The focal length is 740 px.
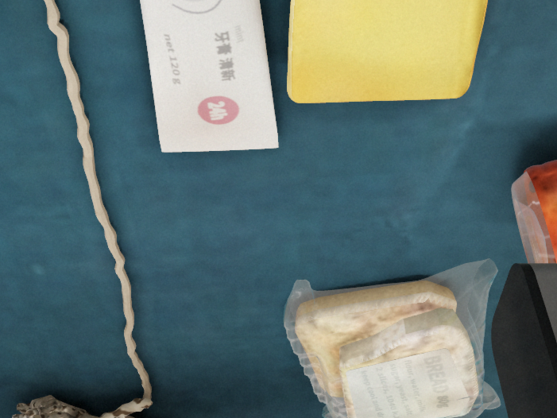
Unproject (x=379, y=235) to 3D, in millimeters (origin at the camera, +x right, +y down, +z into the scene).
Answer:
(52, 14, 382)

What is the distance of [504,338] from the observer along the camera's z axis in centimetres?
12.0

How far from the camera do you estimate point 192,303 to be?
0.420 m

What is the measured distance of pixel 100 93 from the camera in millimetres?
316

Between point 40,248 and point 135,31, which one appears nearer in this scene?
point 135,31

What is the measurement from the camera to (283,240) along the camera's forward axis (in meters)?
0.383

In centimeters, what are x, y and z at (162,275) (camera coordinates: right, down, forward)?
(-6.3, 3.6, 40.2)

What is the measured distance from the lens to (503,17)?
292 mm

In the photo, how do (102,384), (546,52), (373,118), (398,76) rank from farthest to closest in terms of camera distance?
(102,384) > (373,118) > (546,52) > (398,76)

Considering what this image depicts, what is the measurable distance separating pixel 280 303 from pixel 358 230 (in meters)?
0.072

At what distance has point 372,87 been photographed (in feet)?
0.918

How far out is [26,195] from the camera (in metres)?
0.359

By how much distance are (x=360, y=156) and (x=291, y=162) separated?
3.2 centimetres

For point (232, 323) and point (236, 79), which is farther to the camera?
point (232, 323)

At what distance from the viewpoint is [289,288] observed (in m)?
0.411

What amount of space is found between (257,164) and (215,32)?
0.087 metres

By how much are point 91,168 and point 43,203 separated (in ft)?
0.134
